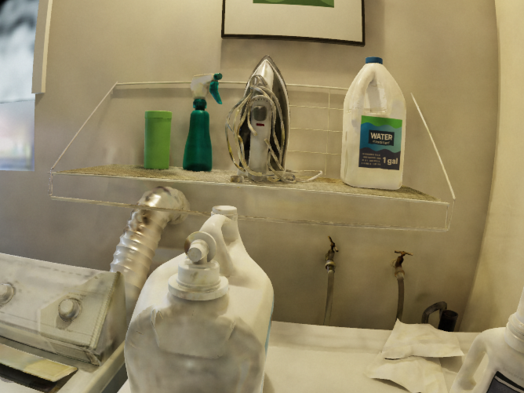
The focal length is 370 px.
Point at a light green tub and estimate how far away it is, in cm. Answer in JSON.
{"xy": [159, 123], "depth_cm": 85.4}
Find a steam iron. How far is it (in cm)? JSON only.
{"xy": [256, 156], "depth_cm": 69.5}
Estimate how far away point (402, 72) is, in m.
0.831
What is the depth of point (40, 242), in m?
1.118
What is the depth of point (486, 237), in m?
0.839
